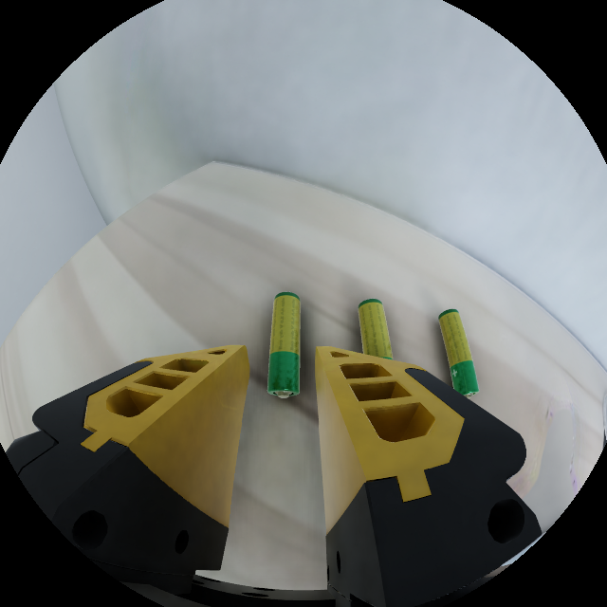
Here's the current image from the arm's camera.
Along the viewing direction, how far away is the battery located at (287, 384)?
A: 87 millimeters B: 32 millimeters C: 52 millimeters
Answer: A
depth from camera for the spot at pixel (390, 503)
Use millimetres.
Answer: 16 millimeters
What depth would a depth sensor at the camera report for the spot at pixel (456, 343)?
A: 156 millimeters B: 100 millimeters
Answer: B
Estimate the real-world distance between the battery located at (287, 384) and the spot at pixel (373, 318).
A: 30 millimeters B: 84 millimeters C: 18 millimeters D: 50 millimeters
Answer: D
